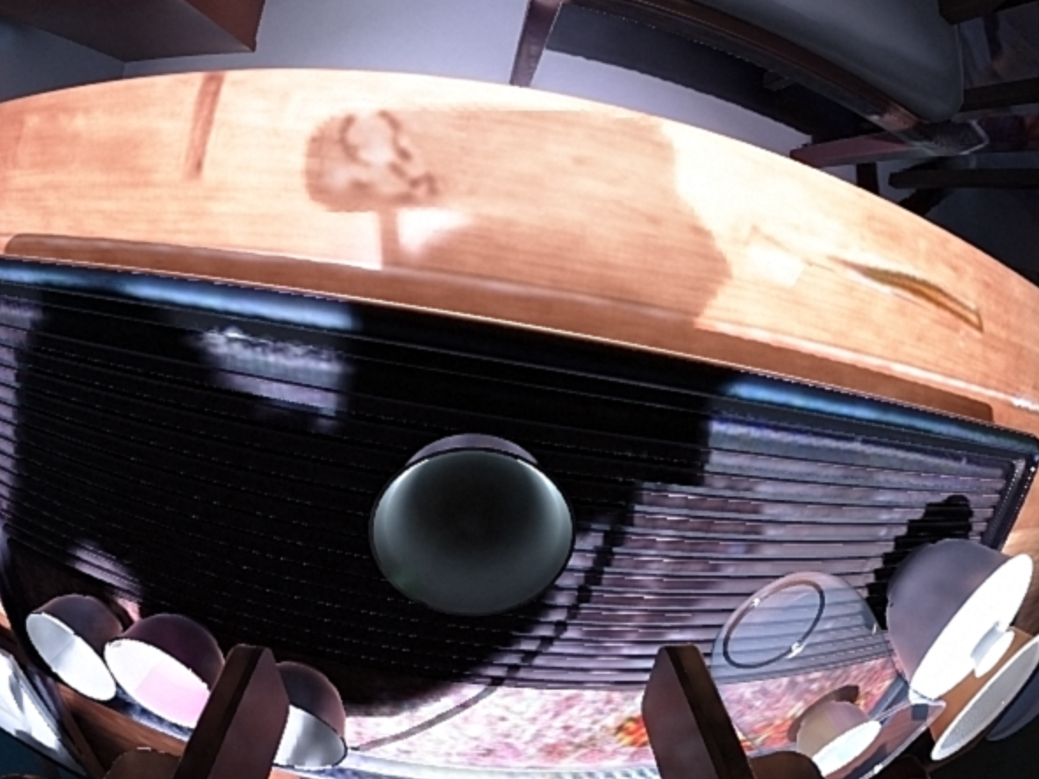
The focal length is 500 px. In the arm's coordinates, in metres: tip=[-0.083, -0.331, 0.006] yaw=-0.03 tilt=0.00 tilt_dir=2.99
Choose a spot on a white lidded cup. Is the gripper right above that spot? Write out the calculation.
White lidded cup: pixel (936, 604)
Where the gripper would land: (468, 491)
Gap right in the image ≈ 0.207 m
Gap up in the image ≈ -0.056 m
Image right, in the arm's axes = (cos(yaw), sin(yaw)) = (cos(-0.03), sin(-0.03)) = (1.000, -0.030)
Image up, in the arm's axes = (-sin(yaw), cos(yaw)) = (0.030, 1.000)
Move = gap right · image right + gap up · image up = 0.207 · (1.000, -0.030) + (-0.056) · (0.030, 1.000) = (0.205, -0.062) m
Target = tip + move = (-0.083, -0.331) + (0.205, -0.062) = (0.122, -0.393) m
Distance to move = √(0.205² + (-0.062)²) = 0.214 m
Lined up (within 0.02 m)? 0.214 ≥ 0.02, so no
